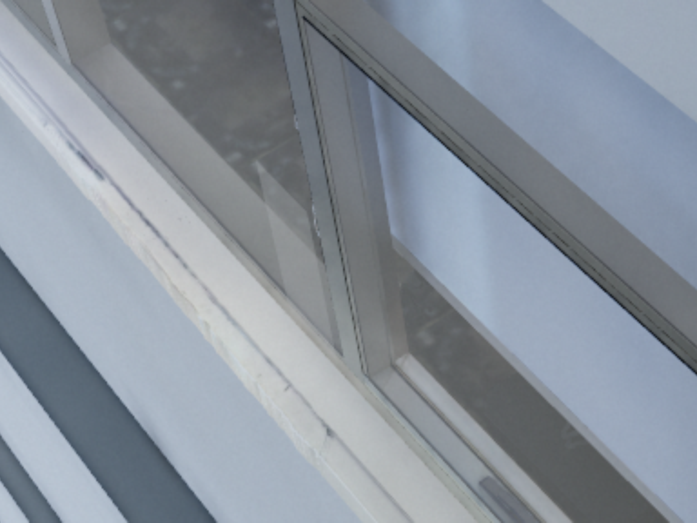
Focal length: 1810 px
> Determine the additional camera distance of the point at 233,340 over the point at 561,229.
Options: 1.15 meters | 1.72 meters | 0.77 meters | 0.52 meters
1.72 meters
> Is the point at 347,431 further away from the camera than the rectangular window panel at pixel 570,411?
Options: No | Yes
Yes
> For the point at 654,315 and the point at 109,273, which is farther from the camera?
Options: the point at 109,273 | the point at 654,315
the point at 109,273
> Distance of the point at 356,66 from the lens?
Options: 3.40 meters | 2.05 meters | 1.24 meters
3.40 meters
> distance from camera to the point at 407,104?
Options: 1.17 meters | 1.96 meters | 3.29 meters
3.29 meters
> What is the distance between the rectangular window panel at pixel 570,411 and the point at 347,431, measured point to point?
Options: 0.65 meters | 1.19 meters
1.19 meters
